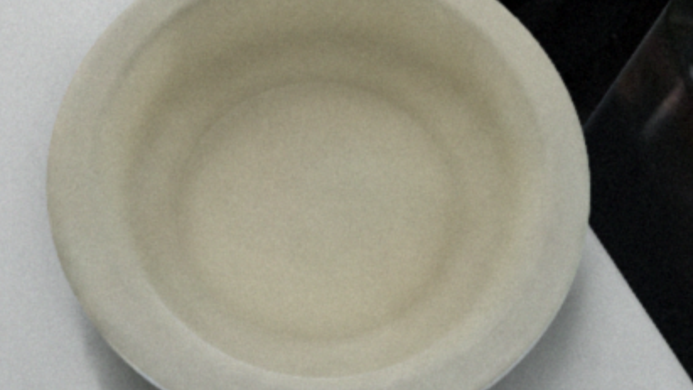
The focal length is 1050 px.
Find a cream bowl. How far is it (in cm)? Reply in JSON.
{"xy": [262, 152], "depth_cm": 34.7}
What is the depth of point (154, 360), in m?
0.28
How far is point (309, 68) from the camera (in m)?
0.36
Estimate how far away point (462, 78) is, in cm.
34.3
